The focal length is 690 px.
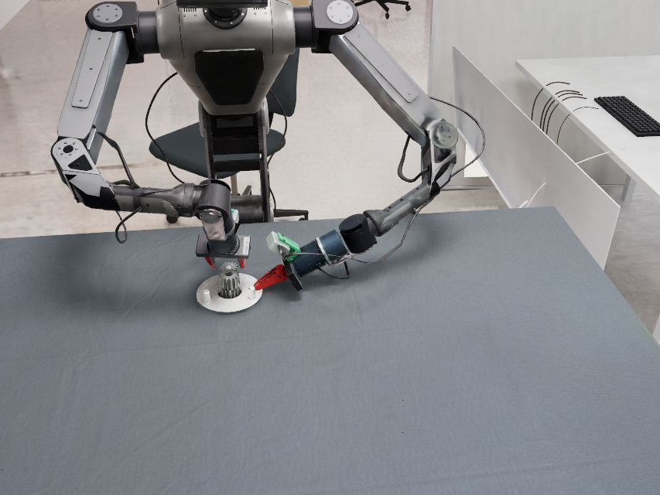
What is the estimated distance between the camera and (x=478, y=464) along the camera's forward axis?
109.1cm

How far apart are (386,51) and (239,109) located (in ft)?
1.46

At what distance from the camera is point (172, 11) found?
145.6cm

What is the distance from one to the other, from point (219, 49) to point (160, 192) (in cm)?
40.5

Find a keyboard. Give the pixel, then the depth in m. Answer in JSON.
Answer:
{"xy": [613, 104], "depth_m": 2.683}

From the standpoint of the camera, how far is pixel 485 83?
9.309 ft

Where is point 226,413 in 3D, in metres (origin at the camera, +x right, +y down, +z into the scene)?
(-0.176, 0.282, 1.181)

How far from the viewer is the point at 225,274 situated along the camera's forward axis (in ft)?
4.71

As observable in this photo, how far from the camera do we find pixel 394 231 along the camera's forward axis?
167.4 cm

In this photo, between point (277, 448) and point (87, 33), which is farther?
point (87, 33)

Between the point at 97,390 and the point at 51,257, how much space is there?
474 mm

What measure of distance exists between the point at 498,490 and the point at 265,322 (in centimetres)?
55.4

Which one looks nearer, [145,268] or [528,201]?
[145,268]

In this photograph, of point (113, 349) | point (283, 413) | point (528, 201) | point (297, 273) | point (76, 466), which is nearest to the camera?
point (76, 466)

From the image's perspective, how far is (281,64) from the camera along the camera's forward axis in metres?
1.59

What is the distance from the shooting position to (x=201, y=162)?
2.82 m

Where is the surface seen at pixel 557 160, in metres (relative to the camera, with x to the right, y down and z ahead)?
(0.747, -0.286, 2.270)

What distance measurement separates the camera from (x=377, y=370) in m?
1.27

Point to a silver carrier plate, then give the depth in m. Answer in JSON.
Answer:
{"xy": [235, 305], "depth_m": 1.416}
